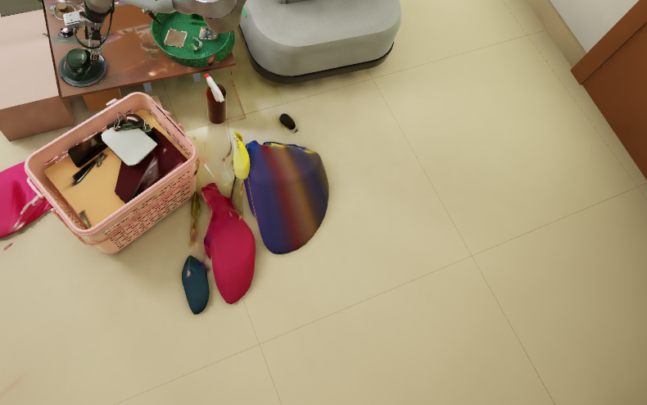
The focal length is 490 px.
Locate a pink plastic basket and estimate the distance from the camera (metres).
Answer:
(33, 171), 1.383 metres

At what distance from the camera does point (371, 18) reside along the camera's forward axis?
1.778 metres

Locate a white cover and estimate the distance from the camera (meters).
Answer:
(128, 143), 1.435 meters

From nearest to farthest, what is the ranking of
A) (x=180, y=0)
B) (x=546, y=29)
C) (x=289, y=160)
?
1. (x=180, y=0)
2. (x=289, y=160)
3. (x=546, y=29)

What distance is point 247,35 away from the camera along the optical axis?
1797 millimetres

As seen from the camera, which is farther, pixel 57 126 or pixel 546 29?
pixel 546 29

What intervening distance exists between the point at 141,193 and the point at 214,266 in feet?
1.085

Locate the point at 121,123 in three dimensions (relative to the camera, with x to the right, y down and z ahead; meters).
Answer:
(-0.633, -0.247, 1.491)

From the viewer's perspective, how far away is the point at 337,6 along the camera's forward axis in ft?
5.795

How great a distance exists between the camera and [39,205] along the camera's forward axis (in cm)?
154.1

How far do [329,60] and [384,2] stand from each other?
0.298 m

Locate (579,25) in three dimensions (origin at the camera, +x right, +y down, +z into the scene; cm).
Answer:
(108.6, -75.6, 212.3)

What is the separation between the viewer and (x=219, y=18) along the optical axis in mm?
1121

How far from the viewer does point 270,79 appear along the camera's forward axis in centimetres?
184.4

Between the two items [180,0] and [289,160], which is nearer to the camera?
[180,0]

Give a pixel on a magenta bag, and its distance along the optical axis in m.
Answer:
(234,247), 1.566 m

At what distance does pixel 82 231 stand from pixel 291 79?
92.6 cm

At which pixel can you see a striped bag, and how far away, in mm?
(275, 174), 1604 mm

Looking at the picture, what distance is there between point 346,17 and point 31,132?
1.179 m

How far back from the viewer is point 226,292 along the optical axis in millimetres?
1532

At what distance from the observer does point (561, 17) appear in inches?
86.28
